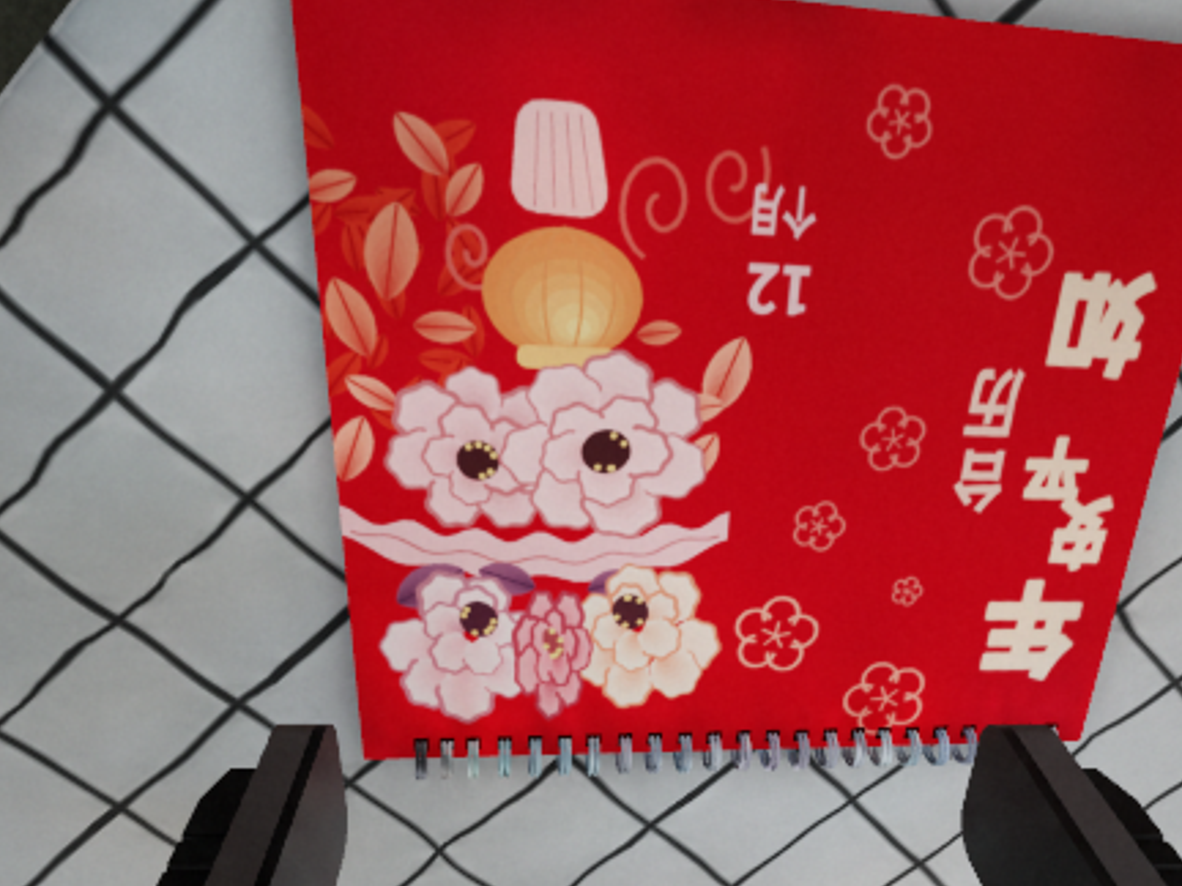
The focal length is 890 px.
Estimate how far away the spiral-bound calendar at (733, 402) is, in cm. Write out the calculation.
Physical size ~ 20.4 cm
Edges: (326, 357), (1156, 450)
Apparent size = sqrt((1156 - 326)**2 + (450 - 357)**2) = 835 px
Distance from the camera = focal length * physical size / apparent size = 890 * 20.4 / 835 = 21.7 cm
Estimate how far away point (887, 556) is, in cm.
22.9
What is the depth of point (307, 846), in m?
0.103
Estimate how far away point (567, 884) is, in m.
0.269
